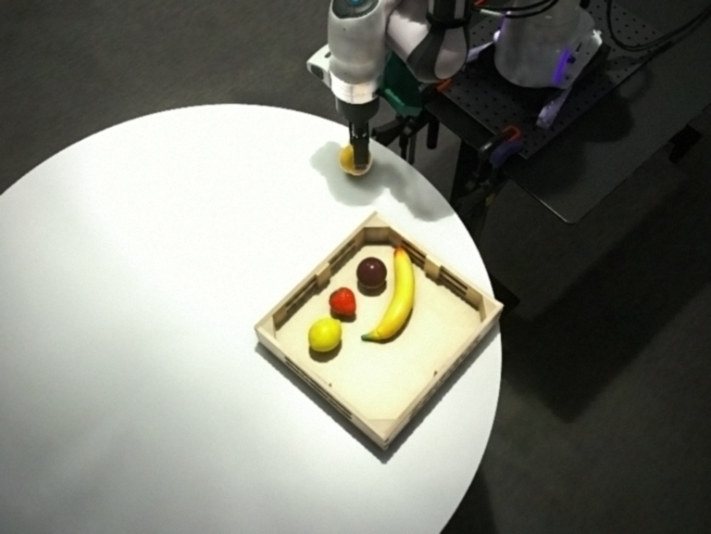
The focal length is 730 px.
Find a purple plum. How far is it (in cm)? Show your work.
Pixel: (373, 276)
Endpoints: (360, 283), (382, 261)
Apparent size = √((382 − 360)² + (283 − 261)²) = 31 px
Actual size ≈ 5.2 cm
Distance from the camera = focal length × actual size / apparent size = 730 × 5.2 / 31 = 122.5 cm
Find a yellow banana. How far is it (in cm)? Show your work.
Pixel: (402, 281)
Endpoints: (379, 339), (410, 260)
Apparent size = √((410 − 379)² + (339 − 260)²) = 85 px
Actual size ≈ 15.1 cm
Distance from the camera = focal length × actual size / apparent size = 730 × 15.1 / 85 = 129.7 cm
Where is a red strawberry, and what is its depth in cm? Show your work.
Pixel: (342, 300)
Endpoints: (342, 287), (342, 314)
Apparent size = 314 − 287 = 27 px
Actual size ≈ 4.5 cm
Distance from the camera = focal length × actual size / apparent size = 730 × 4.5 / 27 = 121.7 cm
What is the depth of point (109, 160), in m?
1.412
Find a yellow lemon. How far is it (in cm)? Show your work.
Pixel: (325, 341)
Endpoints: (308, 334), (341, 334)
Apparent size = 341 − 308 = 33 px
Actual size ≈ 5.4 cm
Distance from the camera = focal length × actual size / apparent size = 730 × 5.4 / 33 = 119.5 cm
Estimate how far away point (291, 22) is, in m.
2.640
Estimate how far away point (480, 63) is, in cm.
145.0
